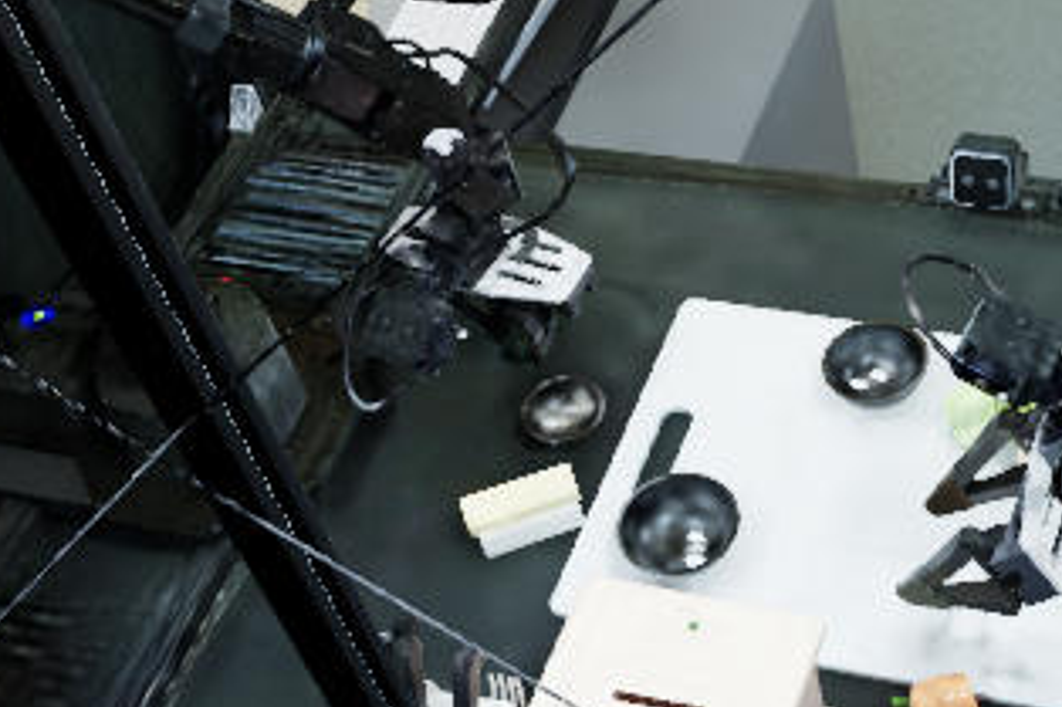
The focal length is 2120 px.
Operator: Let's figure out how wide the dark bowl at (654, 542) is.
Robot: 0.08 metres
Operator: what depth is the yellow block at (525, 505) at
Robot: 1.39 metres
